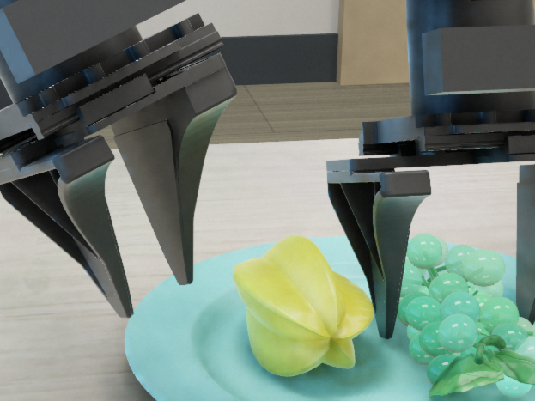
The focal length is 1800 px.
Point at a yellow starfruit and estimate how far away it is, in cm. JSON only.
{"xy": [294, 319], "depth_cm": 78.2}
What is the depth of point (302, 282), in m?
0.80
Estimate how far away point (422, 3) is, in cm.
79.0
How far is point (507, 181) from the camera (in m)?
1.07
